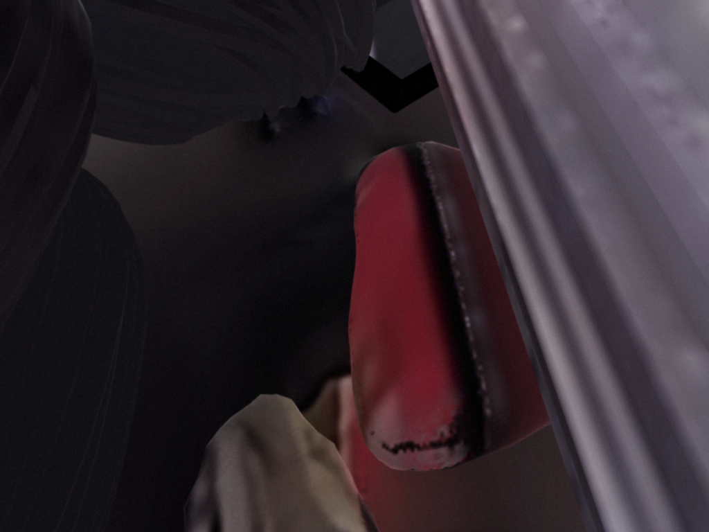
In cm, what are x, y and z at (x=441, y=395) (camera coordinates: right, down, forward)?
(2.2, 3.2, 11.4)

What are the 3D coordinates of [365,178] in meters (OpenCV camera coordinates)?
(0.004, -0.031, 0.163)

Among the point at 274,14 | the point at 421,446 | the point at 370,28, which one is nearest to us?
the point at 421,446

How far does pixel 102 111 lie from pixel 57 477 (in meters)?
0.13

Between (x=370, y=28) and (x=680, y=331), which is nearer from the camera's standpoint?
(x=680, y=331)

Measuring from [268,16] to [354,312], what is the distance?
108 millimetres

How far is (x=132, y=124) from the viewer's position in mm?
180

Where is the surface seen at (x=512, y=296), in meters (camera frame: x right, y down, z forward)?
(0.030, 0.006, 0.089)

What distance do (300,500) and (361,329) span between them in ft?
0.16

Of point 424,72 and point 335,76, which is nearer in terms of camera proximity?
point 335,76

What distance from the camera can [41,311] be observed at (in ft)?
0.45

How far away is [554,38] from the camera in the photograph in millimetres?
95

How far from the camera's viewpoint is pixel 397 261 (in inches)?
5.28

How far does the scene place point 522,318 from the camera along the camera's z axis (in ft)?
0.28

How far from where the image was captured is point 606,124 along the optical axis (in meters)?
0.08

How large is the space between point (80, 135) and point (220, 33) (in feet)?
0.25

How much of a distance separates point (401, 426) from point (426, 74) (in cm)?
19.0

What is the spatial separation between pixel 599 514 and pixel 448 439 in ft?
0.17

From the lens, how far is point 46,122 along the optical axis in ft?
0.30

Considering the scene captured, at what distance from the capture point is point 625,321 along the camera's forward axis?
0.07 m

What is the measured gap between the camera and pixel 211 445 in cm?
14.5

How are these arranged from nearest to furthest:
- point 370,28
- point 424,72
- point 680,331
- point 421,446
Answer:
point 680,331 < point 421,446 < point 370,28 < point 424,72

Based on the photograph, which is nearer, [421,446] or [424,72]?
[421,446]
